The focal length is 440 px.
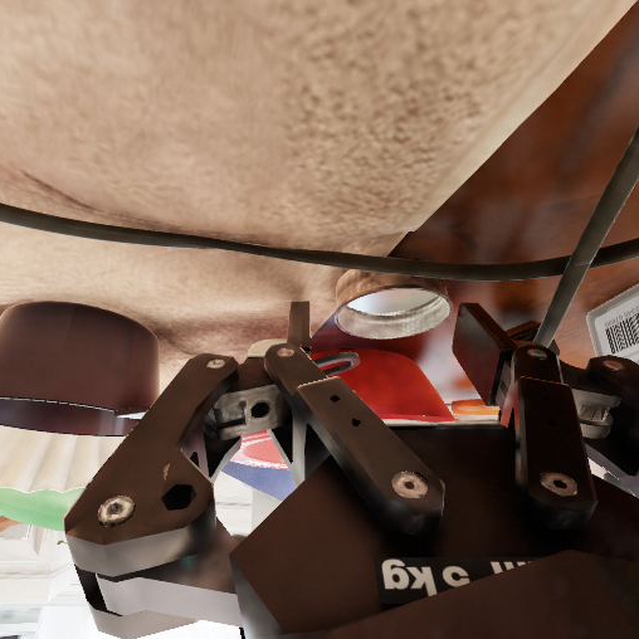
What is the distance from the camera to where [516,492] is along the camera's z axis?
0.255ft

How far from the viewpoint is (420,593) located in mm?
62

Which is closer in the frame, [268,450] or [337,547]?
[337,547]

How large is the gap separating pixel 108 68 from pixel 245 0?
32 millimetres

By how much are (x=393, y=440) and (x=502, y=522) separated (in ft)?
0.073

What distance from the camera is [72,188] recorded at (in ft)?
0.384

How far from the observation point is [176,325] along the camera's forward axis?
0.643ft

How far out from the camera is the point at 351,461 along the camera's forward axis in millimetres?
79

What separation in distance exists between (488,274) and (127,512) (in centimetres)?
11.2

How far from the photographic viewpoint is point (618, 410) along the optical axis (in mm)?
125

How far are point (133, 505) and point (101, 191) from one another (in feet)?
0.276

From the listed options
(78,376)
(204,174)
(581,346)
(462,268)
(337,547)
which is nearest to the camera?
(337,547)

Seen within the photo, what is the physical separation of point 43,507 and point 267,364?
10.16 inches

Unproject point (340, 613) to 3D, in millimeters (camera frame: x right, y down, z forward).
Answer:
(3, 41, 60)

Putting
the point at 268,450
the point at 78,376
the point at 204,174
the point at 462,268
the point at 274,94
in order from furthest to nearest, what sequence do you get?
the point at 268,450 > the point at 78,376 > the point at 462,268 > the point at 204,174 > the point at 274,94

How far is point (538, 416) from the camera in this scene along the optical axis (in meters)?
0.091

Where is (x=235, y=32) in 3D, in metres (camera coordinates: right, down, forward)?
(-0.015, -0.052, 0.080)

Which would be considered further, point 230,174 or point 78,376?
point 78,376

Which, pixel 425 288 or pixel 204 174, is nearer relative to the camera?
pixel 204 174

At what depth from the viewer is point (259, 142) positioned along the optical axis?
102mm

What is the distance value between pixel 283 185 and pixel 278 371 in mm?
49

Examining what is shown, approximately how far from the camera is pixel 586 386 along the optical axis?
0.120m

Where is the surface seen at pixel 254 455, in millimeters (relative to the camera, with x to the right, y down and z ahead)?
(-39, 82, 261)
